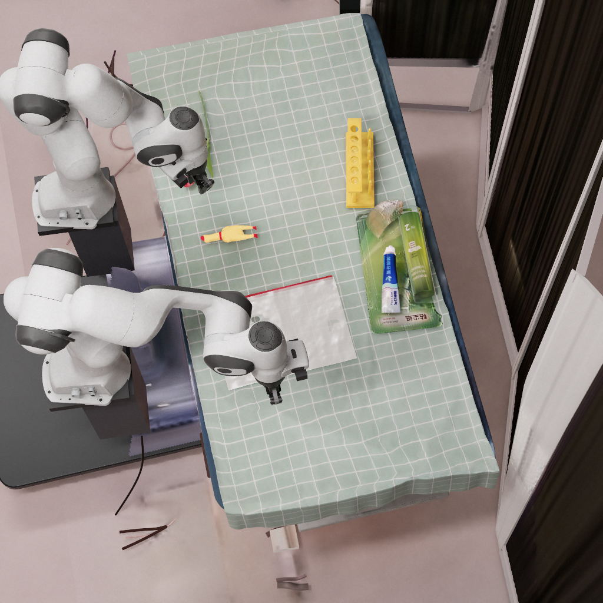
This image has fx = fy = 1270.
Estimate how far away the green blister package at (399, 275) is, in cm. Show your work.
Physical size ≈ 35.9 cm
Edge pixels: (389, 200), (407, 330)
Size in pixels = sqrt((407 - 389)^2 + (330 - 200)^2) = 131 px
Depth = focal length * physical size / size in pixels = 1270 * 35.9 / 131 = 348.0 cm
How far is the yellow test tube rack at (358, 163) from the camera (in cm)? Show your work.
Physical size ≈ 24.5 cm
Edge pixels: (359, 117), (360, 207)
Size in pixels = sqrt((360 - 359)^2 + (207 - 117)^2) = 90 px
Depth = focal length * physical size / size in pixels = 1270 * 24.5 / 90 = 345.7 cm
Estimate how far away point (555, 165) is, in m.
3.135
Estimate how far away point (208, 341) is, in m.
2.709
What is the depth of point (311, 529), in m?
3.791
